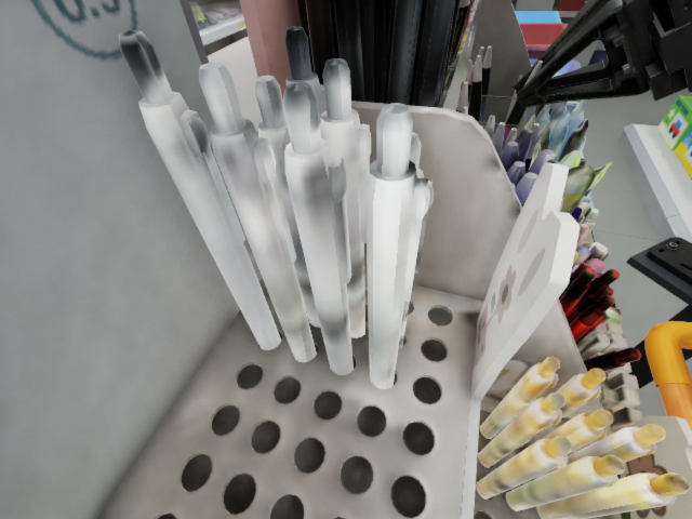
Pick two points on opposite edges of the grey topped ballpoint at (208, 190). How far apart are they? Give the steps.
Actual size ≈ 10.1 cm
Opposite edges: (126, 31), (270, 309)
Size in the image = sqrt((270 - 126)^2 + (309 - 31)^2) = 313 px
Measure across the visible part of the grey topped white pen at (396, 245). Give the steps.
Actual size ≈ 1.3 cm
Opposite edges: (366, 245), (418, 245)
Size in the image = 418 - 366 = 52 px
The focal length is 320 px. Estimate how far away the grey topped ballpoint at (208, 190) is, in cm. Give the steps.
Distance from the camera = focal length * actual size / size in the image = 320 * 10.1 / 313 = 10.3 cm
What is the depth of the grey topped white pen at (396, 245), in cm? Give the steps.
Distance from the camera = focal length * actual size / size in the image = 320 * 1.3 / 52 = 8.0 cm
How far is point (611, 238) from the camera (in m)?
1.58
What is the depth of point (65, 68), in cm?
7.9
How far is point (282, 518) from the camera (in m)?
0.13
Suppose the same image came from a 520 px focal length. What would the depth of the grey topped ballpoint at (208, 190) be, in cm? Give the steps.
Distance from the camera = focal length * actual size / size in the image = 520 * 10.1 / 313 = 16.8 cm
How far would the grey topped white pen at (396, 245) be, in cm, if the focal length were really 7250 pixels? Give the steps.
Distance from the camera = focal length * actual size / size in the image = 7250 * 1.3 / 52 = 181.2 cm
